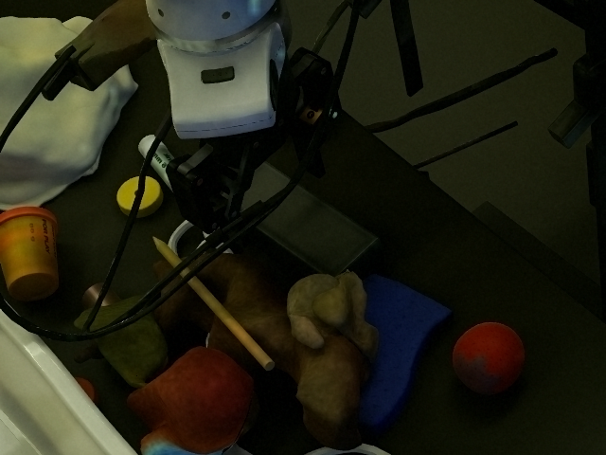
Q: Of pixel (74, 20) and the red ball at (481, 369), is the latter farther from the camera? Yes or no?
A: No.
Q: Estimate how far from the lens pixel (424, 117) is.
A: 226.6 centimeters.
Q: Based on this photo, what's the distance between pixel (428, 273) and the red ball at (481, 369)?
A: 12.5 centimeters.
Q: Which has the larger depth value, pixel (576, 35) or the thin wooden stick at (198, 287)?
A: Pixel (576, 35).
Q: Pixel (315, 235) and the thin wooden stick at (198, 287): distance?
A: 10.4 centimeters.
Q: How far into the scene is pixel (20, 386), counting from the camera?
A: 113.7 centimeters.
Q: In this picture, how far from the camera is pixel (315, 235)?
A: 118.9 centimeters.
